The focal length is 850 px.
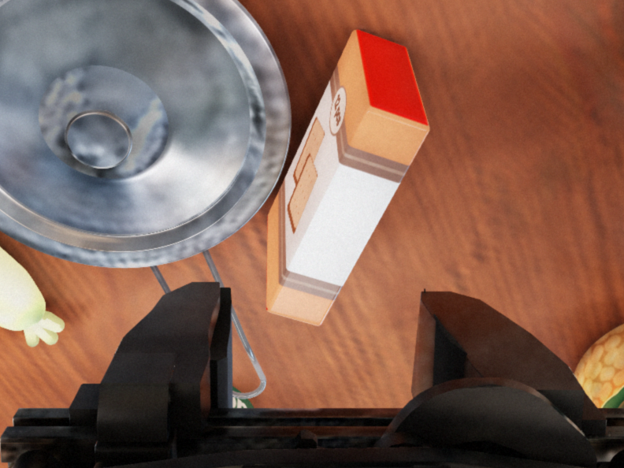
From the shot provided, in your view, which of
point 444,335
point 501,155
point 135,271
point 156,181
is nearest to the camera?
point 444,335

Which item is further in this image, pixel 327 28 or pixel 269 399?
pixel 269 399

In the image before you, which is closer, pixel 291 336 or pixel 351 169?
pixel 351 169

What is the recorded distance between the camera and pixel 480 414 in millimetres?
119

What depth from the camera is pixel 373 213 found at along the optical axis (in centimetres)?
22.7

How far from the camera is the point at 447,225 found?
0.29 meters

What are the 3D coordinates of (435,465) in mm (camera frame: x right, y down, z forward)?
(16, 30, 111)

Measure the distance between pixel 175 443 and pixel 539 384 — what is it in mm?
54

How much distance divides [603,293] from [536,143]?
7.2 cm

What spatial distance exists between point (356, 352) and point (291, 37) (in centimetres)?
13.1

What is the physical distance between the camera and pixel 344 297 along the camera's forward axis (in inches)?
12.12

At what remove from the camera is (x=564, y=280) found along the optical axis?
1.005ft

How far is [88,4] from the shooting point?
0.685 feet

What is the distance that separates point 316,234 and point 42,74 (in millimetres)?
84

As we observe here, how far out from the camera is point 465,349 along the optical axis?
0.14 meters

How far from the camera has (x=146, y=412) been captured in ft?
0.41

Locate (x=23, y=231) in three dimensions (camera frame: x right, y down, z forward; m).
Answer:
(-0.085, -0.001, 0.247)
